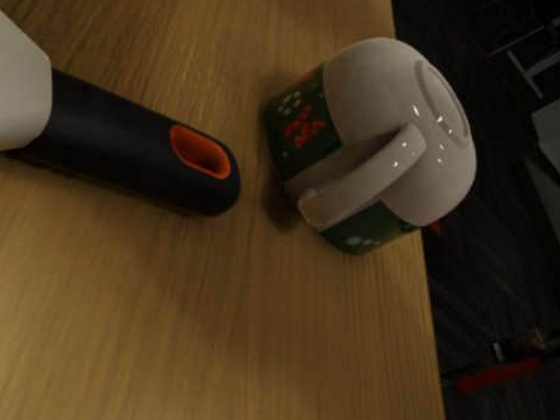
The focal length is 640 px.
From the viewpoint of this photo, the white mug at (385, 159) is 31 cm away.
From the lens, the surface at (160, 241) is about 27 cm away.
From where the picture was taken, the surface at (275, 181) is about 36 cm away.
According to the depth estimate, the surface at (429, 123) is 34 cm from the camera.
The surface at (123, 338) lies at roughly 23 cm from the camera.
